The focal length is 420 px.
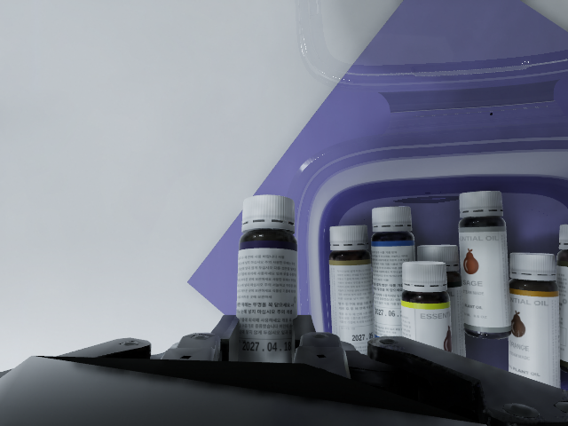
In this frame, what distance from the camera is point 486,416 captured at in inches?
2.92

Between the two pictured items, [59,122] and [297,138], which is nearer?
[297,138]

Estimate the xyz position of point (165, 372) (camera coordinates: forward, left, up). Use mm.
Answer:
(39, 11, -15)

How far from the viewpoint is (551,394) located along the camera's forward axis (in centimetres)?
8.1

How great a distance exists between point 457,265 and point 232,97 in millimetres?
169

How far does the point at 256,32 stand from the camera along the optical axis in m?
0.270

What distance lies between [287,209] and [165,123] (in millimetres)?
146

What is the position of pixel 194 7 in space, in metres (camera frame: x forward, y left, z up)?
(0.276, 0.059, 0.135)

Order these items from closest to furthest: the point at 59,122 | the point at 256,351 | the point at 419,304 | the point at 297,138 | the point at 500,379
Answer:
the point at 500,379 → the point at 256,351 → the point at 419,304 → the point at 297,138 → the point at 59,122

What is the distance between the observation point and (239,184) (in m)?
0.267

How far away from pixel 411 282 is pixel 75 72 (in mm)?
254

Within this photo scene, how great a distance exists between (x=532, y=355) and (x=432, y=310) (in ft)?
0.210

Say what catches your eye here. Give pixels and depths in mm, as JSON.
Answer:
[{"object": "white bottle", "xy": [490, 270], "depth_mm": 220}]

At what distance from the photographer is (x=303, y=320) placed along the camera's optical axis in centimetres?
15.5

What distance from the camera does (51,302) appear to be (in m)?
0.278

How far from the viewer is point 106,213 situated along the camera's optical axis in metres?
0.277

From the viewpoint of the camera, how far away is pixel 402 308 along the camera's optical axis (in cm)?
21.4
